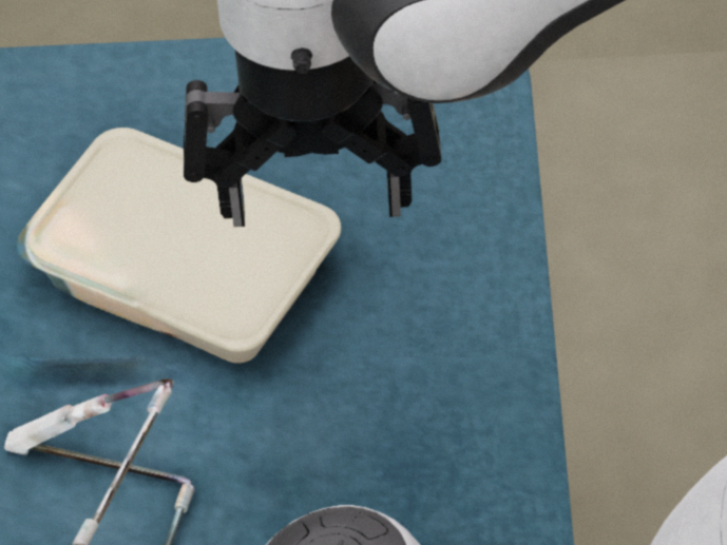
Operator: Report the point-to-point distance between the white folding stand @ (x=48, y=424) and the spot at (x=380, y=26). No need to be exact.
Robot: Approx. 0.6 m.
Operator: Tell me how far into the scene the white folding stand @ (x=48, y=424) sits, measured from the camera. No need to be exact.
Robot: Approx. 1.7 m.
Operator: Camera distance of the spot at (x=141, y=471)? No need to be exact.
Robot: Approx. 1.8 m.
